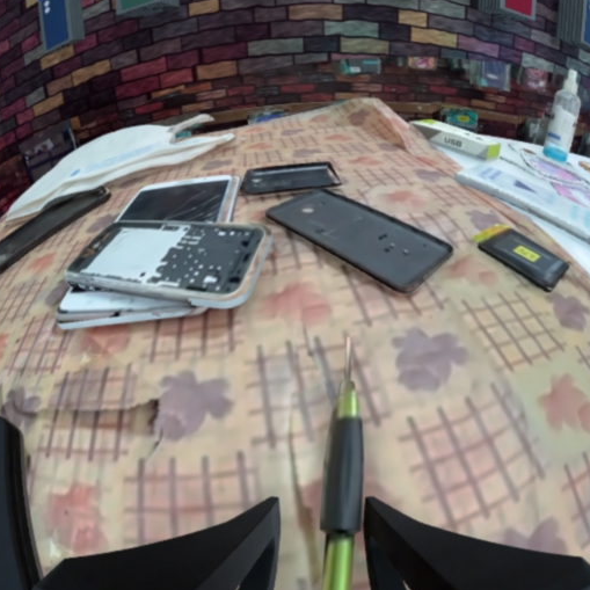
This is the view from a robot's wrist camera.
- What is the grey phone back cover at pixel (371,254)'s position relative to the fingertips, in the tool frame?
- right by 1 inch; up by 4 inches; forward by 4 inches
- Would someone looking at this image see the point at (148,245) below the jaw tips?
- no
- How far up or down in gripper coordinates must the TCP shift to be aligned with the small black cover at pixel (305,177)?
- up by 8 inches
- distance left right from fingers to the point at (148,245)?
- left by 5 inches
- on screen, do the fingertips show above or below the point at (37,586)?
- above
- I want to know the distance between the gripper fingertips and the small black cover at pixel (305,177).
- 11 inches
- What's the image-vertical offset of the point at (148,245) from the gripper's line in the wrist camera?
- up by 4 inches
